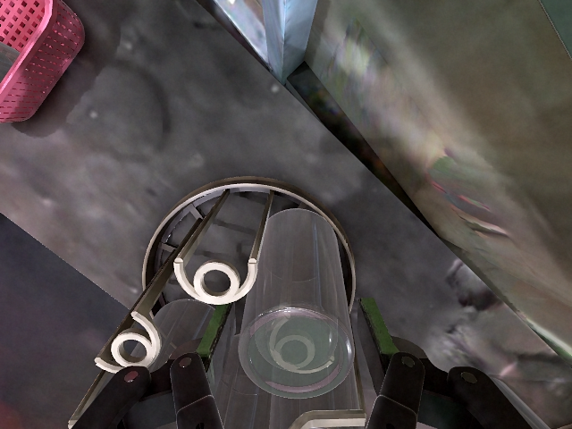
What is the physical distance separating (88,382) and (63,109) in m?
1.04

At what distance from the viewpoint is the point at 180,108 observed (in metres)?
0.23

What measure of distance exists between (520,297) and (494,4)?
1.548 ft

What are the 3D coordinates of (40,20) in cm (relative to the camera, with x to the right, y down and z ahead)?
(-20.5, -16.2, 21.2)

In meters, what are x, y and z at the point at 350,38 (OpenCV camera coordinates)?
(0.093, -0.252, 0.365)

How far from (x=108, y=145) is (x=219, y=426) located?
252 mm

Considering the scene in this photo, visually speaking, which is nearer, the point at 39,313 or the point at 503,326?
the point at 503,326

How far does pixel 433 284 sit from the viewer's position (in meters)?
0.28

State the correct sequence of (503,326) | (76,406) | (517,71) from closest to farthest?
(517,71) → (503,326) → (76,406)

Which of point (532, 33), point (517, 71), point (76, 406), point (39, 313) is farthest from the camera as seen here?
point (76, 406)

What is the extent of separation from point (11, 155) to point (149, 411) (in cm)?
28.2

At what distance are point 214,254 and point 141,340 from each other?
14.2 centimetres

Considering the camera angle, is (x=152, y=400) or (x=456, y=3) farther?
(x=456, y=3)

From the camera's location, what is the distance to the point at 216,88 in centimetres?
22.7

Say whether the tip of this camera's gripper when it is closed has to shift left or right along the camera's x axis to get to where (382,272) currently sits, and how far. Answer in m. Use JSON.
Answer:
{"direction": "right", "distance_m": 0.097}

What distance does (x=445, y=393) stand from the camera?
8.9 centimetres

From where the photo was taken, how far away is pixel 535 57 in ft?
0.59

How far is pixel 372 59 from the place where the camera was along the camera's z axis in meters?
0.36

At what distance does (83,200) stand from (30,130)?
0.07 m

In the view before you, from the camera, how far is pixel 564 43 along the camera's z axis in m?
0.11

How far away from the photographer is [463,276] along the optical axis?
0.899ft

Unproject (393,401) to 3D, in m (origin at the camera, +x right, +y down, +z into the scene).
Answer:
(0.034, 0.059, 0.080)

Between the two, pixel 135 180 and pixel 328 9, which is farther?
pixel 328 9

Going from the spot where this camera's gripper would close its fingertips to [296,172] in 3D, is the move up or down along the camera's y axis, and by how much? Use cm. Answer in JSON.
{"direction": "up", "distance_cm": 9.5}

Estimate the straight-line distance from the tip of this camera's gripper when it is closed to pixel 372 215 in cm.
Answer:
14.4

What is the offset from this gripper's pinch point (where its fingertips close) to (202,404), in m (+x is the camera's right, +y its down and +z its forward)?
(-0.032, 0.005, -0.071)

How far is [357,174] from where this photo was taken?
247 millimetres
